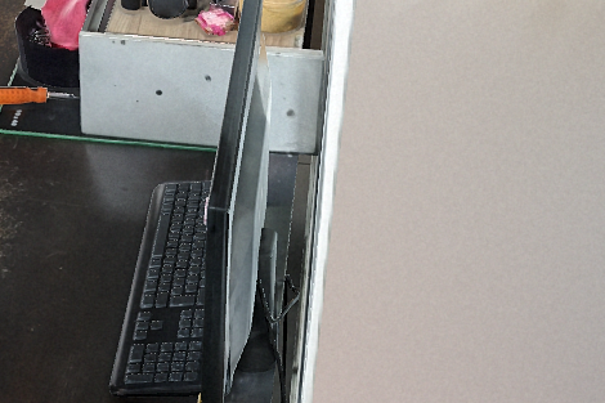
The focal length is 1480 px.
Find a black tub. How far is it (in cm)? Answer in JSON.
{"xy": [61, 72], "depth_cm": 241.2}
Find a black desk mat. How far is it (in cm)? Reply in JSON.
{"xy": [7, 119], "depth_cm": 236.3}
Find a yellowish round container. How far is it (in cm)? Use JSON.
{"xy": [270, 19], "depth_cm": 221.6}
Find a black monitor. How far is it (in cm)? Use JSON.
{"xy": [234, 173], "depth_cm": 162.1}
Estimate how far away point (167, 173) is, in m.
2.271
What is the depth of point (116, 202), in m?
2.208
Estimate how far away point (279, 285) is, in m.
2.072
